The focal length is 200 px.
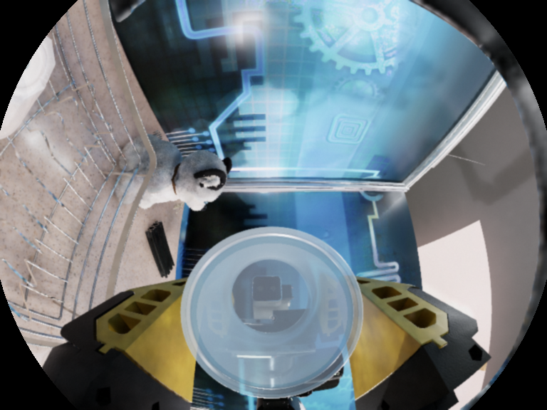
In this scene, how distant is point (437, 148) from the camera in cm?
50.2

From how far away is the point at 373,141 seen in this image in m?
0.54

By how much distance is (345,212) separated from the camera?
0.72m

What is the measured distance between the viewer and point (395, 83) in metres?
0.34

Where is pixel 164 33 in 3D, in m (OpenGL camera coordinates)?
(-0.209, 0.327, -0.227)

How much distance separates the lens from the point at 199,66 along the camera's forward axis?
316mm

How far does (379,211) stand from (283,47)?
0.69 m

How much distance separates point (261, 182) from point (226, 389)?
78.1 cm

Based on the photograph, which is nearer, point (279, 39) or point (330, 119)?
point (279, 39)

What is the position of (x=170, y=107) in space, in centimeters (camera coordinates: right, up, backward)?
(-26.1, 24.7, -40.6)

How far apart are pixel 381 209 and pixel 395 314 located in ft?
2.62

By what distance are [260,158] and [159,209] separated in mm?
351

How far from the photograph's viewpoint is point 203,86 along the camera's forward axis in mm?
365

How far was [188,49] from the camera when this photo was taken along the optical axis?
10.78 inches

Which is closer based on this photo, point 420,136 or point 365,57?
point 365,57

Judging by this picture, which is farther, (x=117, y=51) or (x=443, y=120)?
(x=443, y=120)

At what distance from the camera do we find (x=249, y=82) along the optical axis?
1.209 feet
